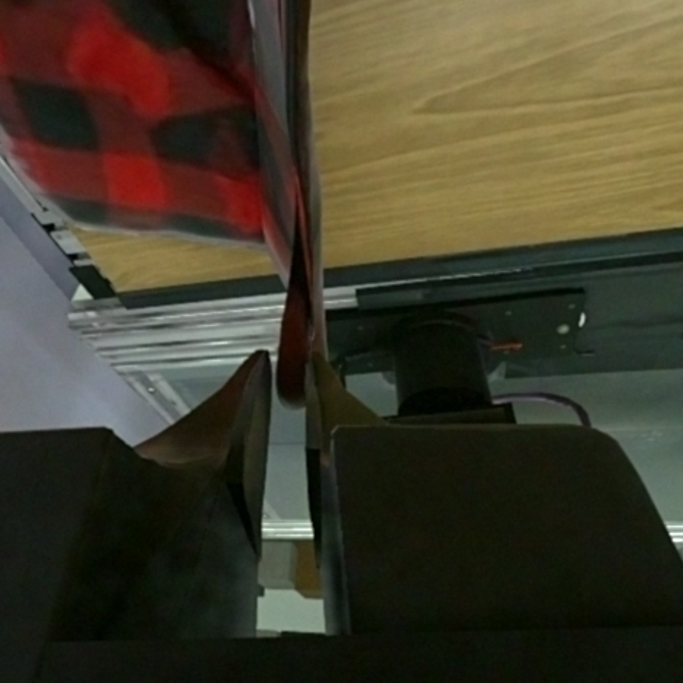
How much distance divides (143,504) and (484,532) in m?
0.025

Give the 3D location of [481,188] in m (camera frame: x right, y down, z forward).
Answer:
(0.080, -0.092, 0.264)

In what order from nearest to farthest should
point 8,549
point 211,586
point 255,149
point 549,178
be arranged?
point 8,549, point 211,586, point 255,149, point 549,178

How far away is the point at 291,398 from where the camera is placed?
0.135m

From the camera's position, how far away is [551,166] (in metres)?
0.252

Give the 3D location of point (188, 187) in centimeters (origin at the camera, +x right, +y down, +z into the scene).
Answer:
(-9.0, -9.2, 25.4)

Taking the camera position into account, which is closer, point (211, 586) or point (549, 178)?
point (211, 586)

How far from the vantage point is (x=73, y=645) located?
2.6 cm

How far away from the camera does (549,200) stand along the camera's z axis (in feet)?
0.887

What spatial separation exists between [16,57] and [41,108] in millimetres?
26

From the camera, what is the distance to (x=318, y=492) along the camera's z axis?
89mm

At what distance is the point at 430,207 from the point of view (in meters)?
0.276

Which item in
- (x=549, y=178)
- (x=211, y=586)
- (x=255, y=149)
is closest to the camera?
(x=211, y=586)

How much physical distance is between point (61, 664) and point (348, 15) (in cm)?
23.0

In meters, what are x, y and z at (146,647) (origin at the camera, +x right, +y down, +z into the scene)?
(-0.010, 0.015, 0.026)

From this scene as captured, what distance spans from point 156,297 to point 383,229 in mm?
185

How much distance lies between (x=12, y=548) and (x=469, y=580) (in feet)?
0.085

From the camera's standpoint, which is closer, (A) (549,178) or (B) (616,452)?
(B) (616,452)

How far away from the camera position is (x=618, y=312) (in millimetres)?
343

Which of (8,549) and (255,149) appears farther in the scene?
(255,149)

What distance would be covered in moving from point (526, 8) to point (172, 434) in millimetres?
221

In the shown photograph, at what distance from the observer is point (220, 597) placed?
72 millimetres

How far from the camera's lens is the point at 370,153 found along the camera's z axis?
246mm
